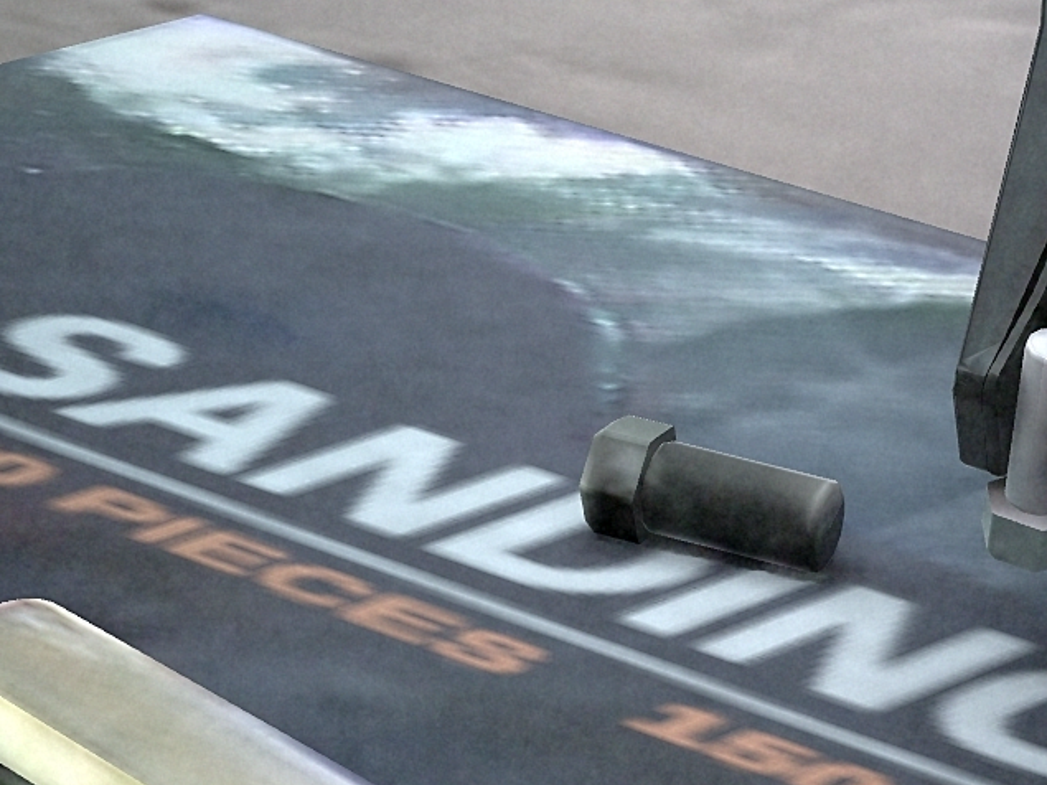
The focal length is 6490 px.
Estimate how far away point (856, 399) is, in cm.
65.9
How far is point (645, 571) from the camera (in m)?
0.609
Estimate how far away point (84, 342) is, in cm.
65.9
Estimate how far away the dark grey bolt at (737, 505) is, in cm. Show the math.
True span ≈ 2.5 cm
Endpoints: (583, 467), (840, 531)
Apparent span = sqrt((840 - 583)^2 + (531 - 467)^2) = 265 px
Distance from the camera = focal length * true span / apparent span = 6490 * 2.5 / 265 = 61.2 cm
